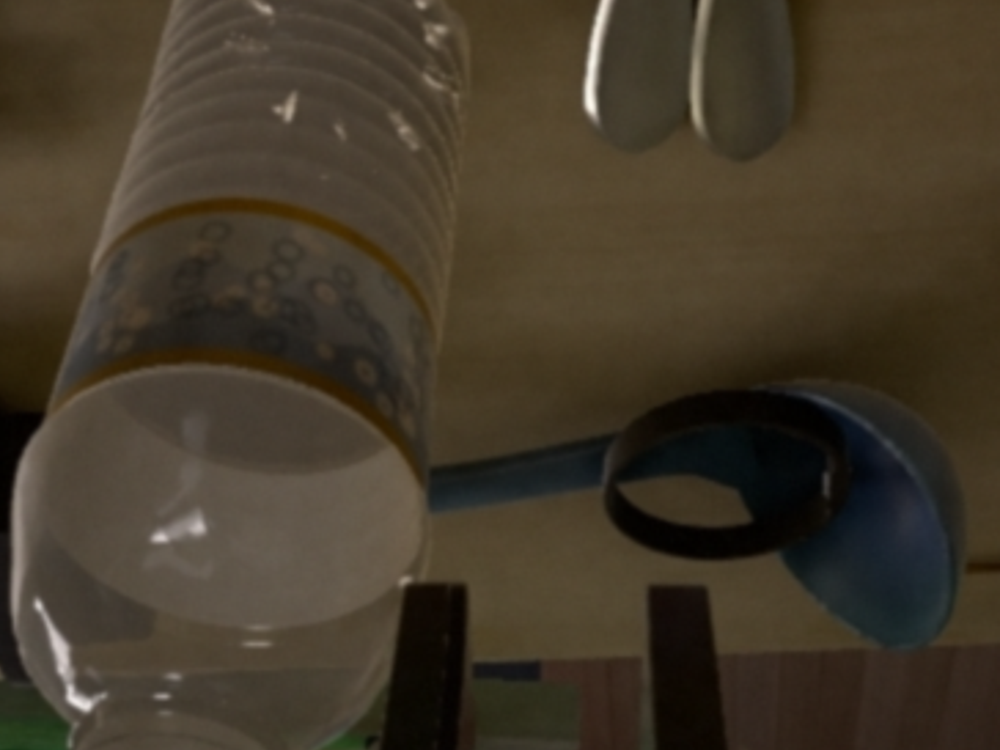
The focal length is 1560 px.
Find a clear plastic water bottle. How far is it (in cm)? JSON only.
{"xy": [196, 388], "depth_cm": 21.9}
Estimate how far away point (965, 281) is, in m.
0.39
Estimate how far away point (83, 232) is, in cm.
37.9
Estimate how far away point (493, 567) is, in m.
0.48
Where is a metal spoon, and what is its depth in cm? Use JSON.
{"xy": [635, 70], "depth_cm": 34.0}
